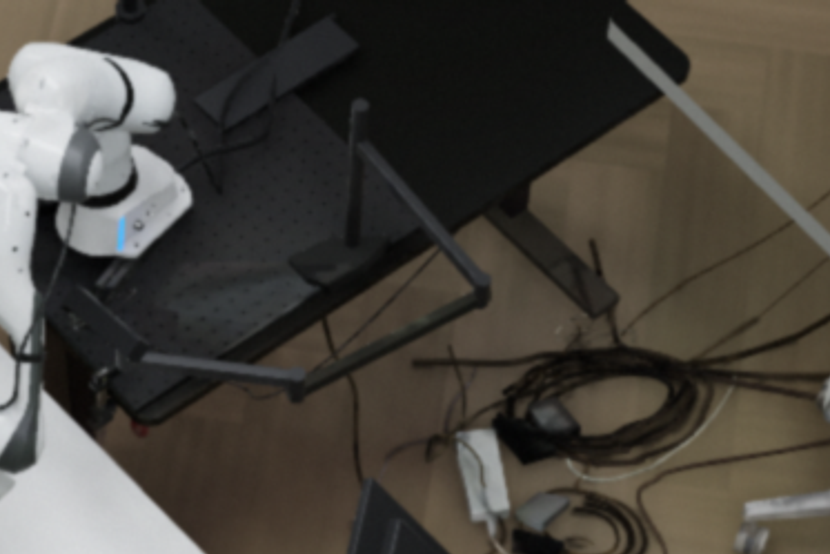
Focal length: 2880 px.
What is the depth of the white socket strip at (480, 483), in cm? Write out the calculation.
Physical size ≈ 8.0 cm
Edges: (463, 487), (505, 479)
Size in pixels = √((505 - 463)² + (487 - 479)²) = 43 px
Depth = focal length · physical size / size in pixels = 2880 · 8.0 / 43 = 535.8 cm
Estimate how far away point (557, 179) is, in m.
5.772
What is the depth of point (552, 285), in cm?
562.1
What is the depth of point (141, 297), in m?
4.623
